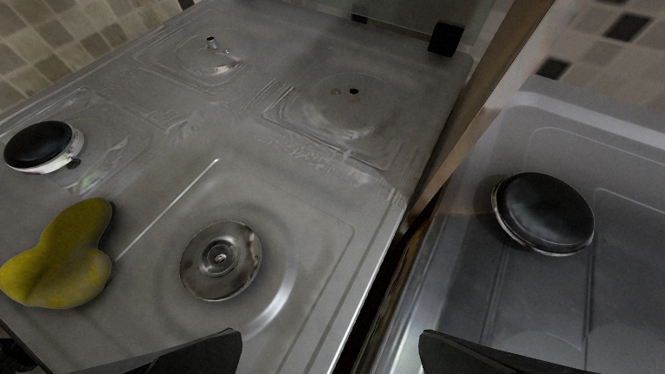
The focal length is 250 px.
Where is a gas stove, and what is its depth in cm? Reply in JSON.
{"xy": [248, 53], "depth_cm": 40.5}
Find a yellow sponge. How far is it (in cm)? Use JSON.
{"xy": [70, 243], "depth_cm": 22.2}
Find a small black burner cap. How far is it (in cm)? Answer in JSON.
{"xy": [23, 150], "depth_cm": 26.5}
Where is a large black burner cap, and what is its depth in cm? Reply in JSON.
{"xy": [539, 195], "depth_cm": 24.2}
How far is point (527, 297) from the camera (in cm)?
22.3
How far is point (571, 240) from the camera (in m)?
0.220
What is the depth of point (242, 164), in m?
0.285
